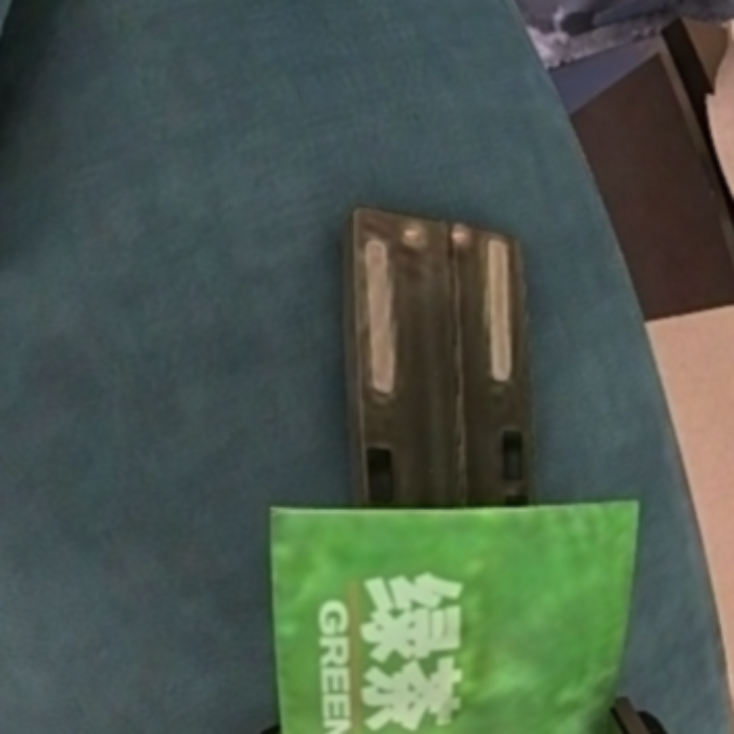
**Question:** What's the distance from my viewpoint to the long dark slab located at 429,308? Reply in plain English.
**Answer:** 0.163m or so.

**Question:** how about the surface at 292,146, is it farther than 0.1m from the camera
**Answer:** Yep.

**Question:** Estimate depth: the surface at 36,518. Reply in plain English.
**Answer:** Maybe 0.143m.

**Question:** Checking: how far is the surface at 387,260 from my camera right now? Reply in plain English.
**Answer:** About 0.160m from the camera.

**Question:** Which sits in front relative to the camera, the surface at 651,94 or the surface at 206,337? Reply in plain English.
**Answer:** The nearer one is the surface at 206,337.

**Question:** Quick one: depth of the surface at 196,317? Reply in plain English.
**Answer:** The surface at 196,317 sits about 0.161m away.

